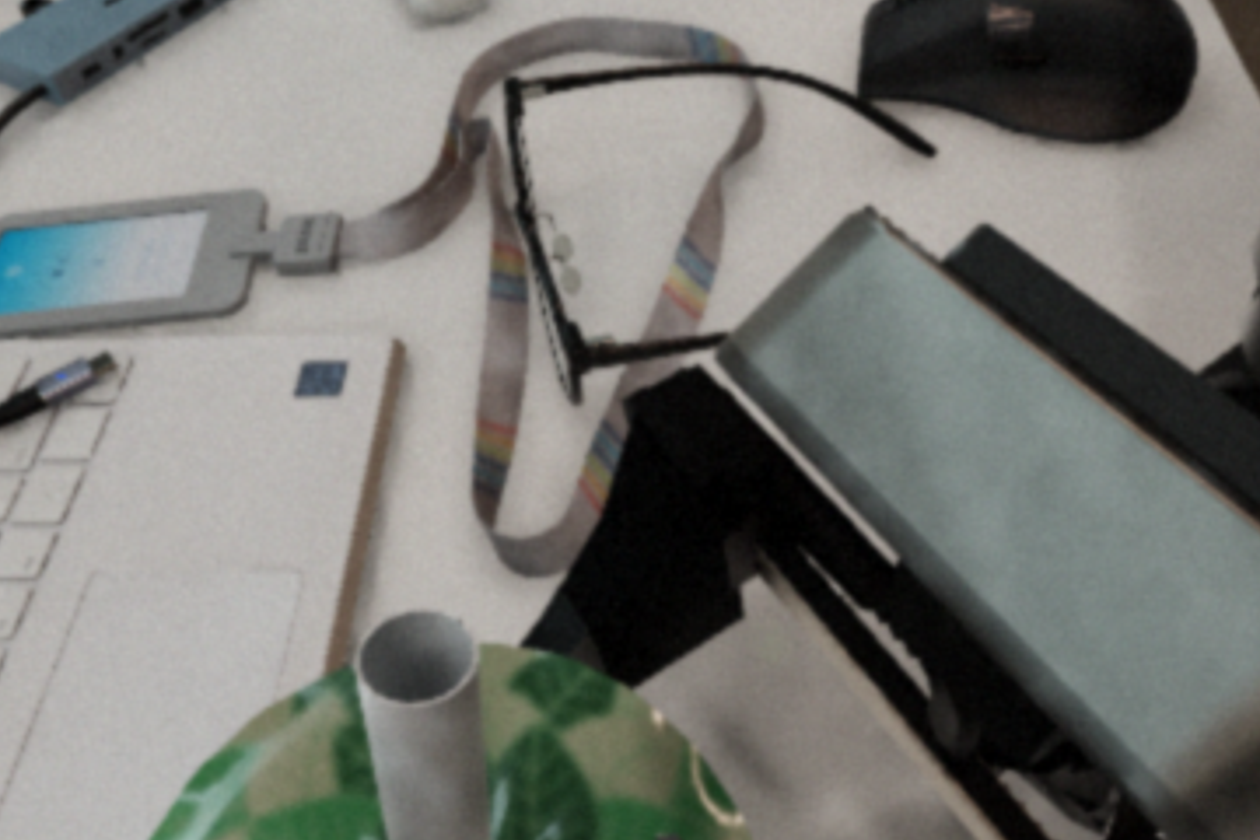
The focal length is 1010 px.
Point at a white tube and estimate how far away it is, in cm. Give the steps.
Position in the image: (425, 691)
Edges: (385, 818), (489, 811)
Span in the image = √((489 - 385)² + (818 - 811)²) = 104 px
True span ≈ 1.1 cm
Depth = focal length × true span / span in the image = 1010 × 1.1 / 104 = 10.7 cm
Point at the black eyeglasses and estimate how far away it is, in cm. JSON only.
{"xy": [568, 334], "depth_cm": 27.6}
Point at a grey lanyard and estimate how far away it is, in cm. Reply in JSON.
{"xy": [194, 236], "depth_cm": 38.9}
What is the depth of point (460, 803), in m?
0.101
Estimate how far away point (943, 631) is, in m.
0.148
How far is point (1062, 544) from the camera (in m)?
0.095
